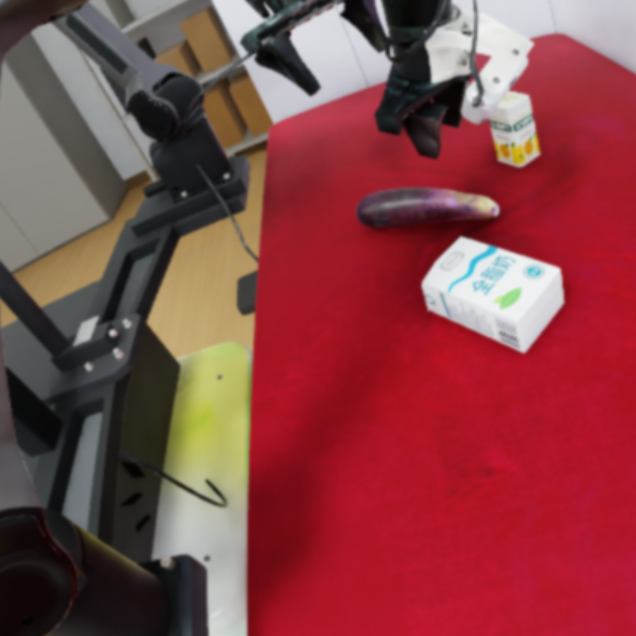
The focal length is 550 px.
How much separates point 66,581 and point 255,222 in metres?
2.275

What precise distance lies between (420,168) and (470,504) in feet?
1.539

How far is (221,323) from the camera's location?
1953 mm

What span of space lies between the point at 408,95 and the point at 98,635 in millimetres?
442

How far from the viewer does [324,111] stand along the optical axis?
3.183 ft

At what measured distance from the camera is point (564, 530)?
30.2 cm

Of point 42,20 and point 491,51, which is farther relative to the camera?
point 491,51

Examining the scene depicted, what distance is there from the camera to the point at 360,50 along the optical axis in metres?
0.957

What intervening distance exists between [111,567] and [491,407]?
0.936 feet

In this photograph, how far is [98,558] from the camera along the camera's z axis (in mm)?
250

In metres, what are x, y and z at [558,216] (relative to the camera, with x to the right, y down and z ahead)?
(0.246, -0.106, 0.516)

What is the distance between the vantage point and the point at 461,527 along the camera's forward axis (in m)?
0.334

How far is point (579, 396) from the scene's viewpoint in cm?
36.6

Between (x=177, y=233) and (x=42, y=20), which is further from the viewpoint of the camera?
(x=177, y=233)

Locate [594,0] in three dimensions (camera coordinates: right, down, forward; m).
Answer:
(0.442, -0.525, 0.706)

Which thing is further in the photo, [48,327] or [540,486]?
[48,327]

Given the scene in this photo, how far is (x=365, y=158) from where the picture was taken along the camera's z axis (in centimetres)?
76.4
